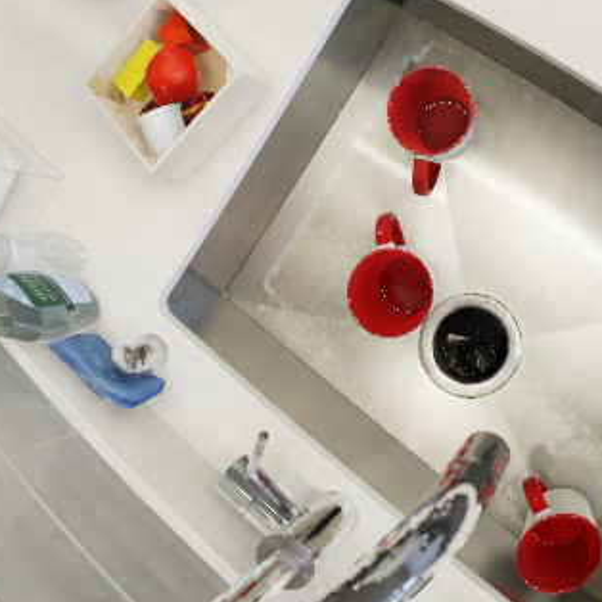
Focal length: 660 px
Looking through the camera, the red rounded toy at x=179, y=71 is about 59 cm away.
Looking through the camera, the wooden box at x=217, y=123 is about 61 cm away.
Taking depth into account, the red rounded toy at x=179, y=71 and point x=453, y=397 are 47 cm apart.
